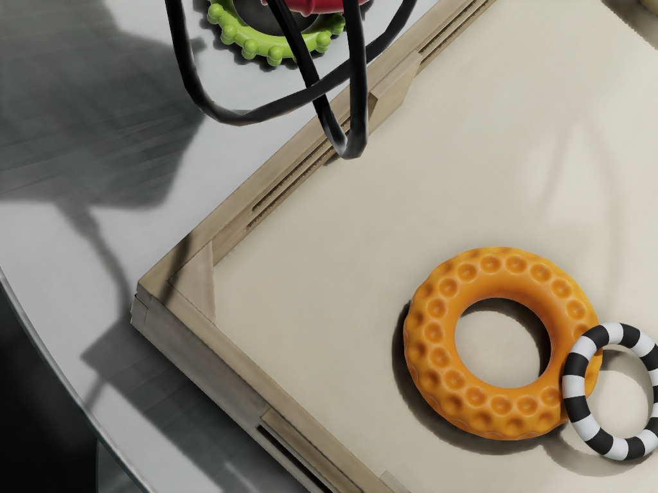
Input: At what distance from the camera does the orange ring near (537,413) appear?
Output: 101.1 cm
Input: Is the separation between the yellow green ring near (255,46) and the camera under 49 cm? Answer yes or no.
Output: no
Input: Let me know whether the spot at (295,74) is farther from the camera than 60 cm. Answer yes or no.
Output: yes
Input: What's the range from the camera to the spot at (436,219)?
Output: 106.2 cm
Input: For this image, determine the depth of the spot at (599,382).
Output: 104.5 cm
